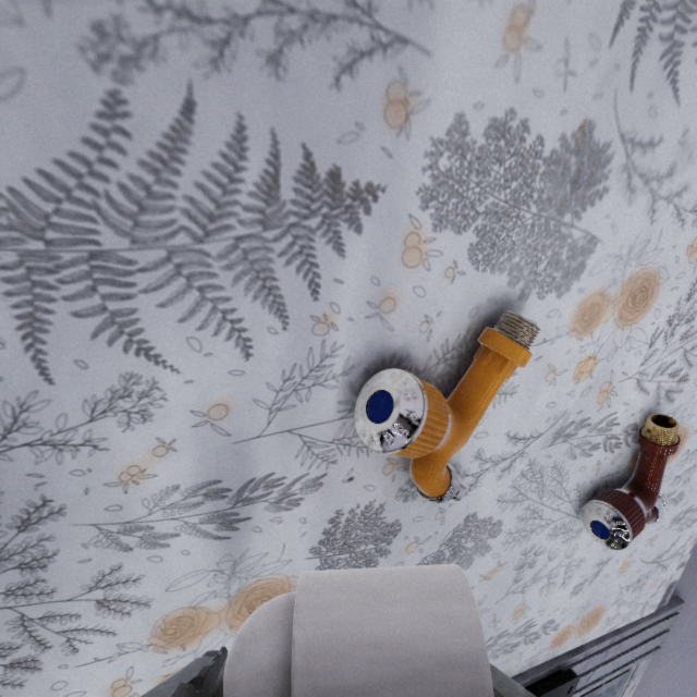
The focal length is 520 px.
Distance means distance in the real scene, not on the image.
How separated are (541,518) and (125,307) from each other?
1.090ft

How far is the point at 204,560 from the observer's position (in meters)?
0.252

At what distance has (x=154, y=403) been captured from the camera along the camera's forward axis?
207 mm

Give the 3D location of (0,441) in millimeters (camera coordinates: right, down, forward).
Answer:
(-123, 33, 186)

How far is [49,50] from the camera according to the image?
14.8 cm

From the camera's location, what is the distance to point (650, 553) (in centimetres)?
51.9

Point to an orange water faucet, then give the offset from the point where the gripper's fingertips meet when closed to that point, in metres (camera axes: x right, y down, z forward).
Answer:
(383, 411), offset (0.018, -0.038, 0.116)

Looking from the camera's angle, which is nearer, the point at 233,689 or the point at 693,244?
the point at 233,689

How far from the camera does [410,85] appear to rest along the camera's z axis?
0.203 metres

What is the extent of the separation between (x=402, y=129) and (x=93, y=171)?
4.54 inches

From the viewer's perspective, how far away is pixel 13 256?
164mm

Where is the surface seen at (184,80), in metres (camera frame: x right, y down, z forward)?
(-0.052, -0.085, 0.167)

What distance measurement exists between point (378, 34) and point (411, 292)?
0.344 ft

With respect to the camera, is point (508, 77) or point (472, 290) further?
point (472, 290)

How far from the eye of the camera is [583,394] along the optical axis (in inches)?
13.66

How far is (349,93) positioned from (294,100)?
22 millimetres

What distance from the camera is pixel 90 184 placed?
16.6cm

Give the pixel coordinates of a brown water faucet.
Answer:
[640,502]
